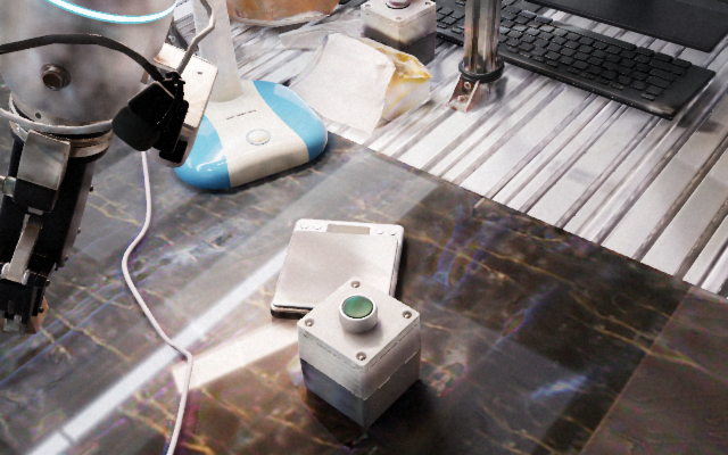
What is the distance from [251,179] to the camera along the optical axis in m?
0.881

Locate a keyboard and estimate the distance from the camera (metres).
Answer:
(627, 64), 1.003 metres

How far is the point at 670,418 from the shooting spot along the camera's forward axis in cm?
64.1

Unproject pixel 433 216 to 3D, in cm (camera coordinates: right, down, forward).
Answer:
(7.0, -1.1, 83.2)

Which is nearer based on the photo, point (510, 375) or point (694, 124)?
point (510, 375)

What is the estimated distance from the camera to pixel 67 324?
73.7 cm

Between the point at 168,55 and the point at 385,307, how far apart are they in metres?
0.245

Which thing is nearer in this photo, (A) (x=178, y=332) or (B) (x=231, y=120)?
(A) (x=178, y=332)

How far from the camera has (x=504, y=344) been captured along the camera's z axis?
703mm

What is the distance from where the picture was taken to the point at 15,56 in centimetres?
49.6

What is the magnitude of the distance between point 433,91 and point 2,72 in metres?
0.593

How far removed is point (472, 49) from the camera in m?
0.967

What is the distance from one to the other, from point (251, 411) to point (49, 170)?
0.802 feet

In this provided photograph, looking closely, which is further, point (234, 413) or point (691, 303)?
point (691, 303)

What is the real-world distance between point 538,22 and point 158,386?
69.5 cm

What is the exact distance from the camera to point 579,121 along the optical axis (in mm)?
953

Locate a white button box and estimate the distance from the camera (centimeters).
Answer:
(365, 365), 59.5 centimeters

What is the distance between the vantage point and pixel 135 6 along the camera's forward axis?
0.474m

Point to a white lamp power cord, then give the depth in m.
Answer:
(130, 282), 0.768 m

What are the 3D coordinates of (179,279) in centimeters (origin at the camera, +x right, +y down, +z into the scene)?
(-17.2, 4.8, 77.6)
